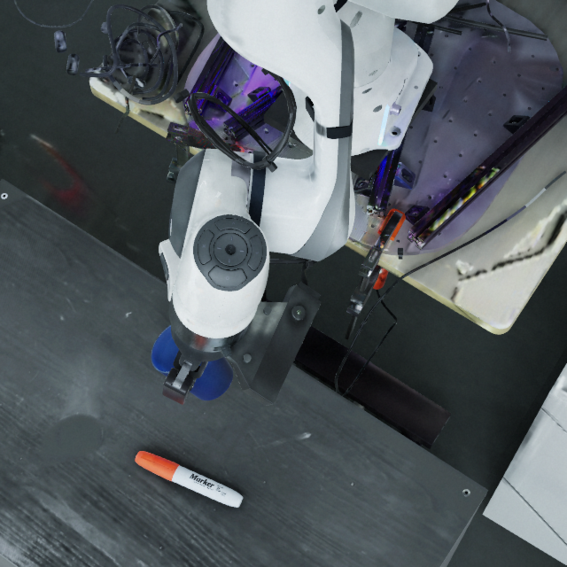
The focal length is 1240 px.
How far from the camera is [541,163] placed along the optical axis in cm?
170.5

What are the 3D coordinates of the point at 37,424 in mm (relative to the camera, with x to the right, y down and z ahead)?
(-299, 172, 1504)

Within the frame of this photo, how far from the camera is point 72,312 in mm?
1572

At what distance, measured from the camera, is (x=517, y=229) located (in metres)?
1.66

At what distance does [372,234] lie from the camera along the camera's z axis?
1.64 meters

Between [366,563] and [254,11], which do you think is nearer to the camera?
[254,11]

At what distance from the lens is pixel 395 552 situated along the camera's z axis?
143.9 cm

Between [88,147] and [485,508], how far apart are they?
109.4 centimetres

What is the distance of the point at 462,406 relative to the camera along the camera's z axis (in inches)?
91.71

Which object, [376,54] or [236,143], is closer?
[376,54]

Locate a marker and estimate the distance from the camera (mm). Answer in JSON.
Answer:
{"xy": [185, 477], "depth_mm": 1459}

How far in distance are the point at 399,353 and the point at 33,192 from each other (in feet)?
2.68

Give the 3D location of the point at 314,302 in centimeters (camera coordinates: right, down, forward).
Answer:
(3.4, 2.1, 133.3)

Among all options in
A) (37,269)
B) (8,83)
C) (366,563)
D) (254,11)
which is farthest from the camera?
(8,83)

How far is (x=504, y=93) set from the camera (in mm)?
1742

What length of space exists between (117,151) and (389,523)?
1.34 metres

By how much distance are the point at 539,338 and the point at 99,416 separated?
3.745 feet

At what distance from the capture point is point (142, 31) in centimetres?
177.6
